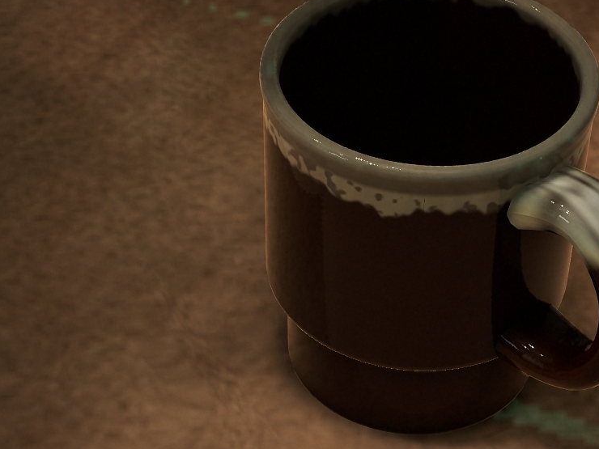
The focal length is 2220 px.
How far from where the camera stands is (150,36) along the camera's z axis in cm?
64.8

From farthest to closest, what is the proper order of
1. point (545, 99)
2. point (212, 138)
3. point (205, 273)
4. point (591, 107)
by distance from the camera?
1. point (212, 138)
2. point (205, 273)
3. point (545, 99)
4. point (591, 107)

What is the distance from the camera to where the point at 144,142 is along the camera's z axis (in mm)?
609

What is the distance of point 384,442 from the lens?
1.721 feet

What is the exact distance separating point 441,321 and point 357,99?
6.9cm

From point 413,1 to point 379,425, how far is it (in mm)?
100

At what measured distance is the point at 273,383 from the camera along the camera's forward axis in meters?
0.539

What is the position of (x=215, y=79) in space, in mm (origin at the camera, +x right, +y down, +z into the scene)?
(-24, -41, 632)

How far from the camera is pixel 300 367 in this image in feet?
1.757

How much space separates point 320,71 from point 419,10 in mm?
27

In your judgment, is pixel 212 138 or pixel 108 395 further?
pixel 212 138

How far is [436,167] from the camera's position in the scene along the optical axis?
1.533 ft

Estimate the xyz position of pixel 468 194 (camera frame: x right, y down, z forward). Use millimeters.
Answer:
(36, -6, 471)

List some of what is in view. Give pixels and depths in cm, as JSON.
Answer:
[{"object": "brown mug", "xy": [386, 310], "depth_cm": 49.4}]

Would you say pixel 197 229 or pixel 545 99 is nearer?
pixel 545 99

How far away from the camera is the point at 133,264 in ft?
1.872

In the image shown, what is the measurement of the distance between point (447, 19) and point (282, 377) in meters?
0.096

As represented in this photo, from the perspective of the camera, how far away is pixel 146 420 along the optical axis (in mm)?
528
